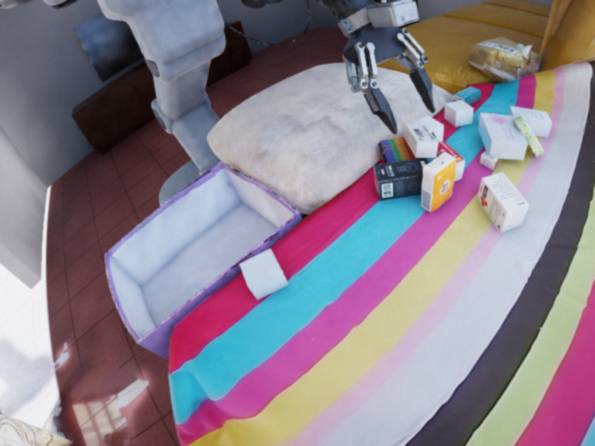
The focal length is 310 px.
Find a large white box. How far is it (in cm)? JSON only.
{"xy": [508, 145], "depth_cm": 39.1}
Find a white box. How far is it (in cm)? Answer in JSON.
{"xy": [424, 145], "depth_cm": 40.6}
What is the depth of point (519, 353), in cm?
24.6
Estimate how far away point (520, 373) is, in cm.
23.2
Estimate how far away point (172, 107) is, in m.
0.897
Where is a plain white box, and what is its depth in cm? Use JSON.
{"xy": [260, 280], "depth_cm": 35.4}
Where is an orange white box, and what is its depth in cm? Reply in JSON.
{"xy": [445, 173], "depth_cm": 35.8}
